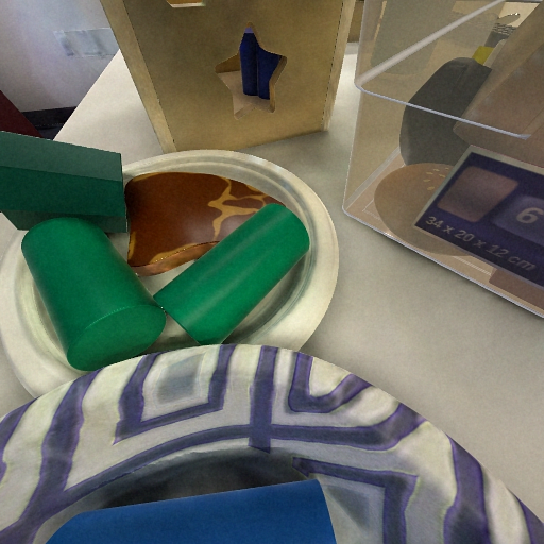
range to the green cylinder located at x=196, y=291: 7.0 centimeters
range to the spot at x=500, y=259: 8.9 centimeters
range to the spot at x=174, y=6: 10.8 centimeters
range to the spot at x=301, y=332: 7.7 centimeters
range to the spot at x=160, y=203: 11.6 centimeters
